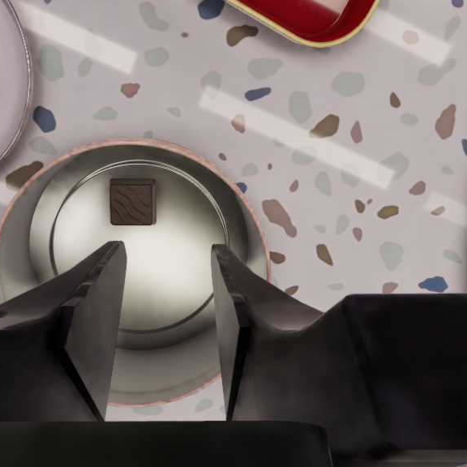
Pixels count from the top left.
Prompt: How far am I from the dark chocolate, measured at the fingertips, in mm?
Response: approximately 91 mm

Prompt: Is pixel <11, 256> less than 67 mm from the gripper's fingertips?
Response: no

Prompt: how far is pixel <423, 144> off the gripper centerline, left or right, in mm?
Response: right 153 mm

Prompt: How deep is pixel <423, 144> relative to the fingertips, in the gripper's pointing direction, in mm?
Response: approximately 110 mm

